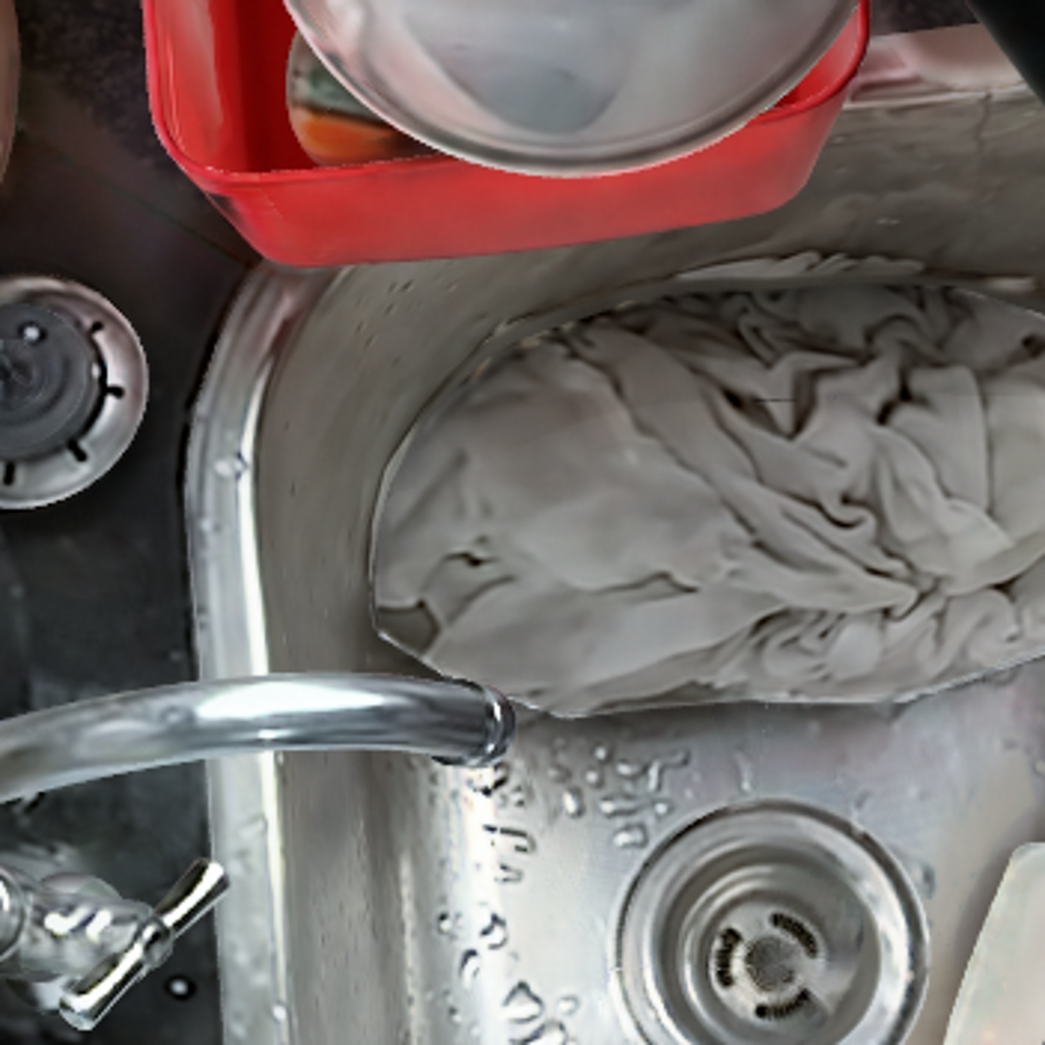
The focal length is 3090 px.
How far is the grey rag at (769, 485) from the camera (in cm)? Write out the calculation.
Real size ~ 13.5 cm
Endpoints: (761, 291), (780, 702)
Size in the image = sqrt((780 - 761)**2 + (702 - 291)**2) = 411 px
Distance from the camera = focal length * real size / size in the image = 3090 * 13.5 / 411 = 101.5 cm
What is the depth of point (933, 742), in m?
1.02
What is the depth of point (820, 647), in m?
0.99
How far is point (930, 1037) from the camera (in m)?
1.00
